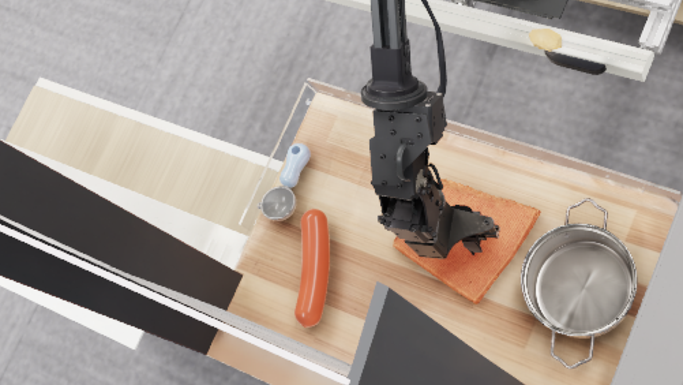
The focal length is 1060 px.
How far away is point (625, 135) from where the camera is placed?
1601mm

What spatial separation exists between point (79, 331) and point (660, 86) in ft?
3.434

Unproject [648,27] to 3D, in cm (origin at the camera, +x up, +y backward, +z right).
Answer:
(15.9, -101.8, 29.7)

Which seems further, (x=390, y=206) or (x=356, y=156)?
(x=356, y=156)

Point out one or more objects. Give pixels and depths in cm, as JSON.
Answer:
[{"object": "silver metal pot", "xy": [578, 294], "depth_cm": 94.2}, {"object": "grey scoop", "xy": [299, 153], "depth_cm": 107.4}, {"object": "red hot dog", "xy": [311, 317], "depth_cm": 100.8}]

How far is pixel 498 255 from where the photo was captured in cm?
97.3

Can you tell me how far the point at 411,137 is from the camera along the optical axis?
803 mm

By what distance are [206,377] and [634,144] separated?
77.0 cm

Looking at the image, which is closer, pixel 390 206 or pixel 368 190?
pixel 390 206

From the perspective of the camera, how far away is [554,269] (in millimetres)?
957

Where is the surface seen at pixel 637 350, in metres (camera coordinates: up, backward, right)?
(-0.101, -0.680, 0.190)

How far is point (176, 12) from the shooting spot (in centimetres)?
200.1

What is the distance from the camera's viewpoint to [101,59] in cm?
203.1

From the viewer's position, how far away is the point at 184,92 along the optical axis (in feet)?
6.346

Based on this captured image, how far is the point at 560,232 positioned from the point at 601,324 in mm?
87

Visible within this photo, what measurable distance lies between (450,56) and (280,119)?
315 mm

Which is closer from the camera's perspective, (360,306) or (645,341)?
(645,341)

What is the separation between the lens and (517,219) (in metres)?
0.975
